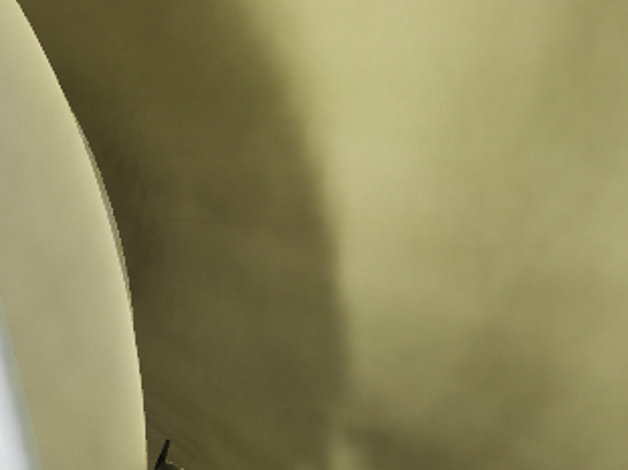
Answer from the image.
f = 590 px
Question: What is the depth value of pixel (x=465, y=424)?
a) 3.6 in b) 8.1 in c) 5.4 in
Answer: a)

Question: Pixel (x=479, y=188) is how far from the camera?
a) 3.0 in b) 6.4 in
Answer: a)

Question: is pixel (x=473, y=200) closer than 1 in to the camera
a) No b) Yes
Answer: a)

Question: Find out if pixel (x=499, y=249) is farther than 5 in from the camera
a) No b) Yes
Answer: a)

